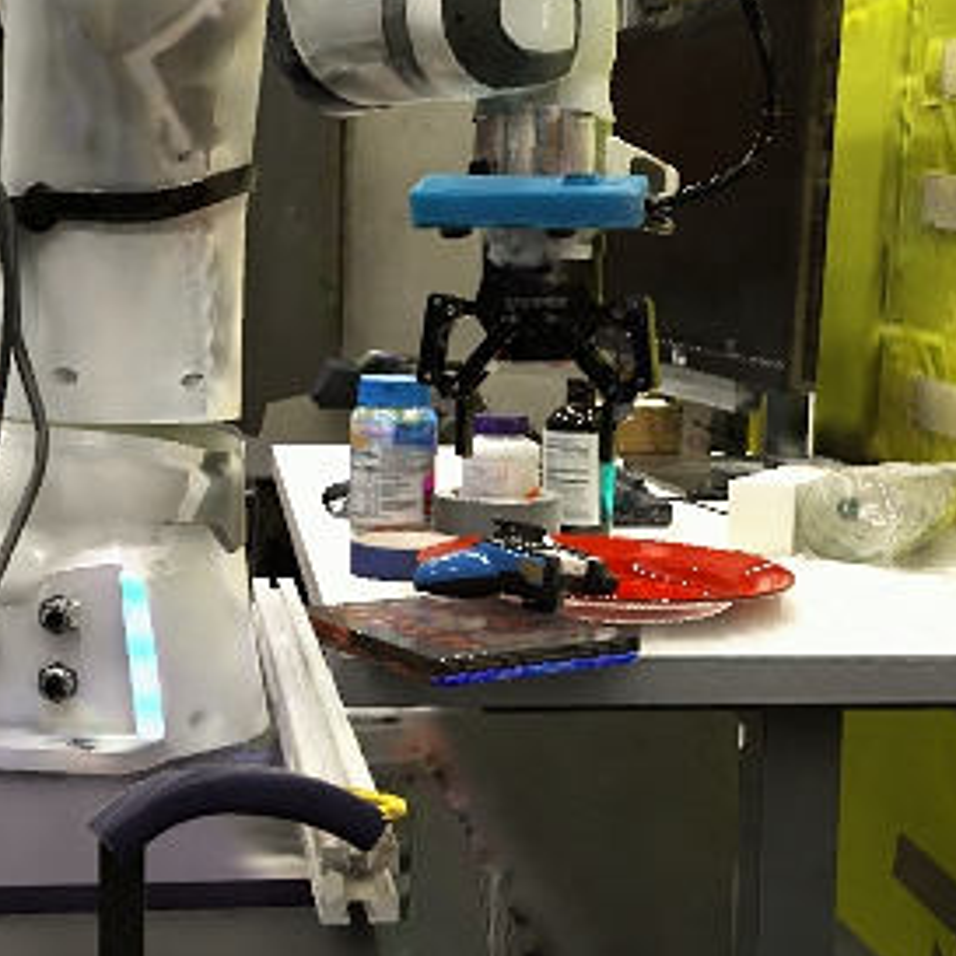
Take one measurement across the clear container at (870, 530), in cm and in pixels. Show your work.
True size ≈ 8.1 cm
Opposite edges: (882, 465), (882, 567)
Size in pixels = 567 - 465 = 102 px
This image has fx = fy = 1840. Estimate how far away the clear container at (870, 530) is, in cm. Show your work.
Distance = focal length × true size / size in pixels = 1840 × 8.1 / 102 = 146.1 cm
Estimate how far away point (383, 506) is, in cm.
149.5
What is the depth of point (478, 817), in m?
1.92
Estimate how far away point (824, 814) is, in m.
1.16
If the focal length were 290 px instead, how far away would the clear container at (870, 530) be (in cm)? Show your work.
Distance = focal length × true size / size in pixels = 290 × 8.1 / 102 = 23.0 cm
